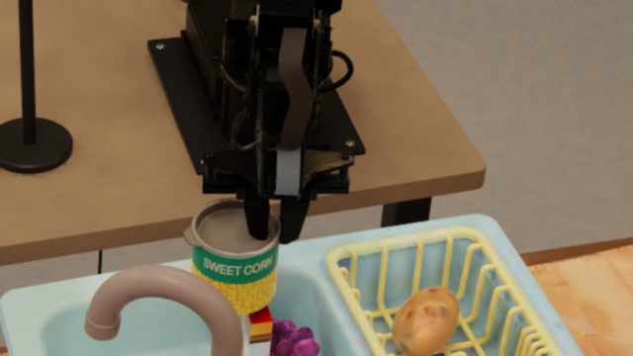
1. Depth check: which is nearer the camera, the yellow dish rack @ column 414, row 239 or the gray faucet @ column 171, row 283?
gray faucet
2. I'd like the distance from the camera to the surface at column 324, row 53. (Unit: metres)
1.5
3. What's the camera depth reading for the surface at column 300, row 338? (Unit: metres)
1.3
4. Is distance camera to the surface at column 404, row 218 smaller than 2.3 m?
yes
5. depth from camera for the surface at column 378, row 238
(Unit: metres)
1.4
